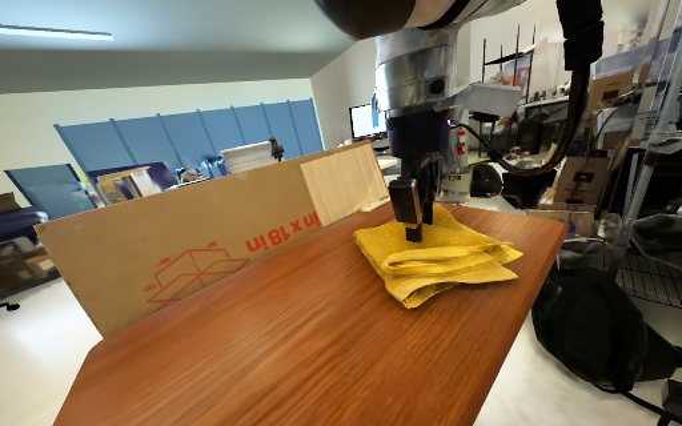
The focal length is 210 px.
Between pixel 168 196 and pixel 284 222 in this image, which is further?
pixel 284 222

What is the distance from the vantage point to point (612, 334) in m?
0.72

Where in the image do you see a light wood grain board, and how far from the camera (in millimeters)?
(336, 175), 495 millimeters

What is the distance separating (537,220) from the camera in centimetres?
33.1

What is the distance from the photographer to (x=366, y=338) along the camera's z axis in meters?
0.20

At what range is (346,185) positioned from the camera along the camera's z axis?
0.51 metres

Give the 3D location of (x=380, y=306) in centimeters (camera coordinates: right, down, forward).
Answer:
(4.4, 10.6, 23.4)

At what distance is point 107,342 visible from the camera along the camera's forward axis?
0.26m

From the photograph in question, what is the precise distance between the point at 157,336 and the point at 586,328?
4.052 feet

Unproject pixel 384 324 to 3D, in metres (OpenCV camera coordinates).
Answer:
(0.045, 0.114, 0.213)

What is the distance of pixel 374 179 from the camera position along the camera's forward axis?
0.55m

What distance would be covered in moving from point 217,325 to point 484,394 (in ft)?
0.91

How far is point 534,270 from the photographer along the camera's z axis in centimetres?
23.9

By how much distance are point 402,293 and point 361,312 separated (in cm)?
5.1

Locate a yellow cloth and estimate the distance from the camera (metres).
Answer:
[410,274], 0.249 metres

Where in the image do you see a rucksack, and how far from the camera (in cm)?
(589, 338), 71.0 cm

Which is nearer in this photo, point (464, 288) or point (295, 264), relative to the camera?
point (464, 288)

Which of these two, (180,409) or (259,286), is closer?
(180,409)

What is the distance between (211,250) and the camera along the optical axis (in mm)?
359

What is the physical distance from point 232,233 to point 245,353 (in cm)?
22.1
